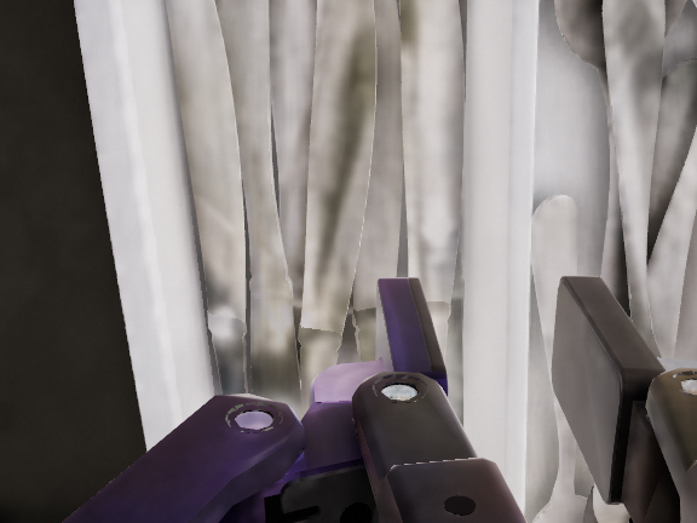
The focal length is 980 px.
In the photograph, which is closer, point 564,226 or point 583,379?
point 583,379

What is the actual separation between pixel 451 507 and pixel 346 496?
0.027m

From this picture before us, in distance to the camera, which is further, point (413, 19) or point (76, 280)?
point (76, 280)

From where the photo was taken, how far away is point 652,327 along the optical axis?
0.285m

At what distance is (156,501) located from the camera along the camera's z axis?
10.2 cm

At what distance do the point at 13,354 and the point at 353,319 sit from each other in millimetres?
105

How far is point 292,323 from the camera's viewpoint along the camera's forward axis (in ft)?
0.930

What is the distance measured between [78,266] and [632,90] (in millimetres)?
163

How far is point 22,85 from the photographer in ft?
0.871

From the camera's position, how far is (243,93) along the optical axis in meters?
0.256

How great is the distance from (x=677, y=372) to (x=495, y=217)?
123 mm

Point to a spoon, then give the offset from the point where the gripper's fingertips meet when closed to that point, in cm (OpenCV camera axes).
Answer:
(637, 98), offset (5.2, -5.4, 8.7)

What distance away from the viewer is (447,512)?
0.094 meters

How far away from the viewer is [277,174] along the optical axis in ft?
0.902

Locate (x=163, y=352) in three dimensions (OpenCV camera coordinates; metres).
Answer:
(-0.047, 0.023, 0.249)

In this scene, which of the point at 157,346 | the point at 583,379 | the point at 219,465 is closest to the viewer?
the point at 219,465

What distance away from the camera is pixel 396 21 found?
0.253m

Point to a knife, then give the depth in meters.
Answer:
[349,65], 0.248 meters

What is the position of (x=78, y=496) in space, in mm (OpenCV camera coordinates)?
(-88, 77, 318)
